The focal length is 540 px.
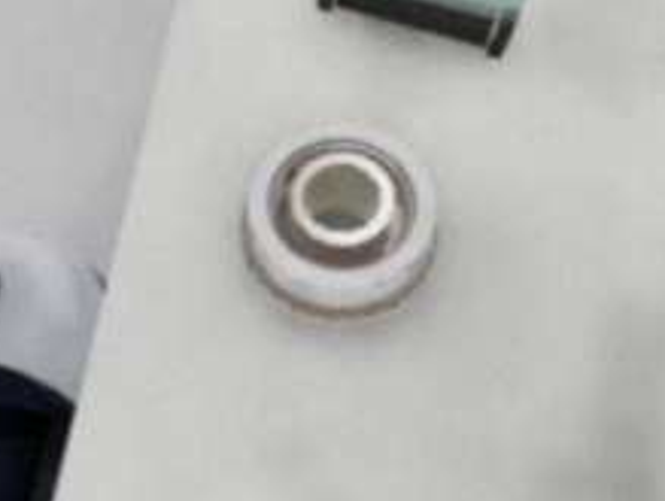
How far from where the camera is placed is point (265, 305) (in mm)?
150

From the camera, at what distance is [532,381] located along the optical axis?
0.476 feet

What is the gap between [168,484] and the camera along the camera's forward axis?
0.128 metres

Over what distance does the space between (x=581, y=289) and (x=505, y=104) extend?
64mm

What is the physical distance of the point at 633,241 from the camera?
0.164 m

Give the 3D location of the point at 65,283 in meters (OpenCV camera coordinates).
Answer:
(-0.263, 0.036, 0.505)

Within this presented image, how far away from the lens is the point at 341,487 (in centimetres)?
13.0

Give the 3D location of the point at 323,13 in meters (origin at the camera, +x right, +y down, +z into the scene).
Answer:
(-0.005, -0.079, 0.196)

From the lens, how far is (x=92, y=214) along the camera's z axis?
0.906 meters

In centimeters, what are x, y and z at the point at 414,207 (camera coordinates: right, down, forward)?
(2.0, -0.9, 14.1)

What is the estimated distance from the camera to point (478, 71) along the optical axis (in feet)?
0.616

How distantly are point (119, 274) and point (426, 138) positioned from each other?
0.102 m

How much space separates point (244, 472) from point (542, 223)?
0.111m

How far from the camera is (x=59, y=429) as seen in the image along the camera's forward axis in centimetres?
53.7

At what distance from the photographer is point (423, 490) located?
13.1 centimetres
